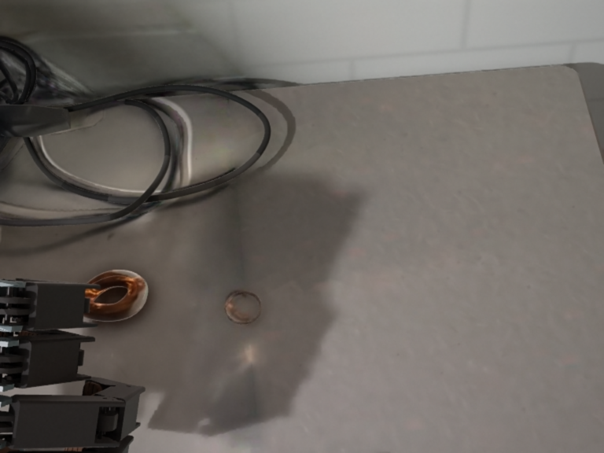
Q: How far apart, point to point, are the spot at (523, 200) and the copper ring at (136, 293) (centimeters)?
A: 26.0
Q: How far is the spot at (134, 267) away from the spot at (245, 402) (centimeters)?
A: 12.3
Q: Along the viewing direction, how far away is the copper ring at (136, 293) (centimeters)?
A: 57.1
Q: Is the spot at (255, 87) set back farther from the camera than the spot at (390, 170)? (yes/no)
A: Yes
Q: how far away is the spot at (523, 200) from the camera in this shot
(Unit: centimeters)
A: 60.4
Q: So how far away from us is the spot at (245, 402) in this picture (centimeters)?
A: 53.8
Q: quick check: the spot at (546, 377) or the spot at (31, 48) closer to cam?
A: spot at (546, 377)
